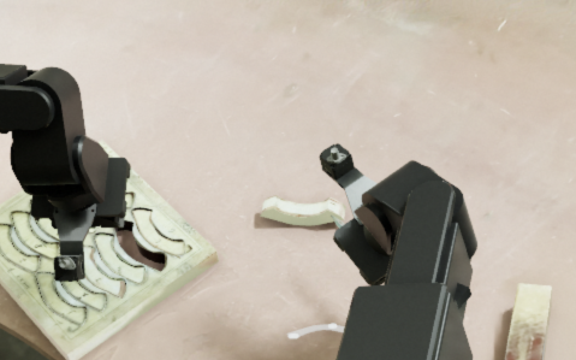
depth of point (355, 229) relative to point (399, 264), how much more

0.6 ft.

Check which of the puzzle board located at (93, 318) and point (401, 328) is farther from the camera.

The puzzle board located at (93, 318).

If I'm looking through this camera, how far away is the long wooden block located at (532, 307)?

5.2 ft.

Of point (182, 220) and point (58, 187), which is a longer way from the camera?

Point (182, 220).

Please report the distance between the lens and point (90, 201).

5.0 ft.

Estimate the real-world distance between point (63, 273) and the puzzle board located at (93, 318).

0.5 ft.

Point (63, 273) — depth?

4.9 ft.

Estimate the true distance between the long wooden block located at (532, 307) and point (355, 229).

0.7 ft.

